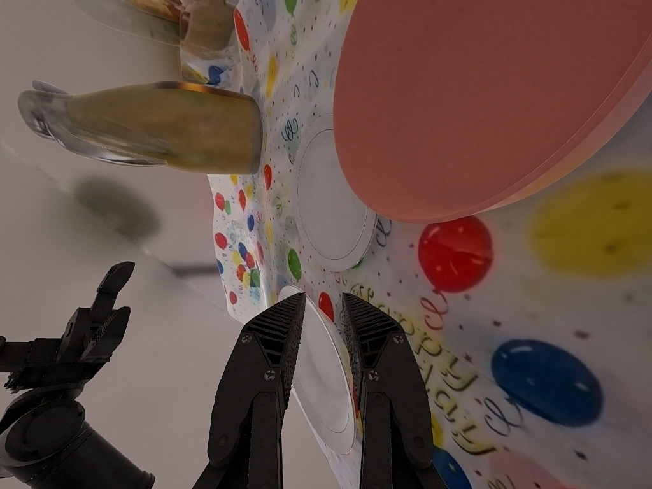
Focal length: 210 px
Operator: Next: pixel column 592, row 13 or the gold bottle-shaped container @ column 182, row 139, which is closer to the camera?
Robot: pixel column 592, row 13
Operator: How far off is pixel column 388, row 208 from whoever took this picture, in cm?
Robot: 10.7 cm
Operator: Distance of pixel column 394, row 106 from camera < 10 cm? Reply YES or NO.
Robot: NO
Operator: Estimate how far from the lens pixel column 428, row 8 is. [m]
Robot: 0.104 m
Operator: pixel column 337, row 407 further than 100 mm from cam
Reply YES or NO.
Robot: YES
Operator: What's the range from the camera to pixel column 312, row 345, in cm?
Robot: 31.8 cm
